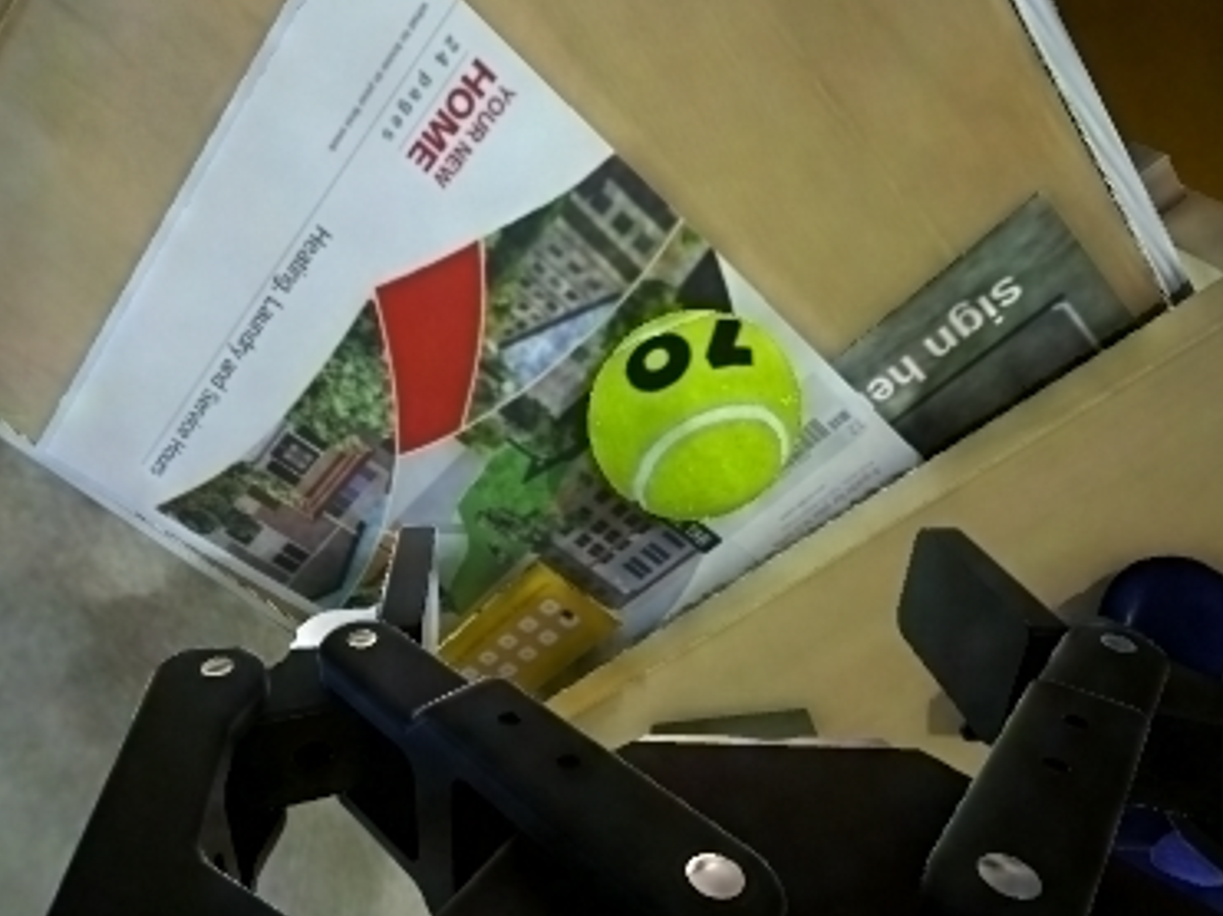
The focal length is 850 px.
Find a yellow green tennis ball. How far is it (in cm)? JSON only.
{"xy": [726, 380], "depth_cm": 24.2}
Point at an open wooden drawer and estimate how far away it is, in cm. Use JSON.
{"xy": [901, 57], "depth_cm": 24.4}
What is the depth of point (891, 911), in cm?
7.6
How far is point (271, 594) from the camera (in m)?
0.378
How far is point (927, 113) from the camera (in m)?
0.252
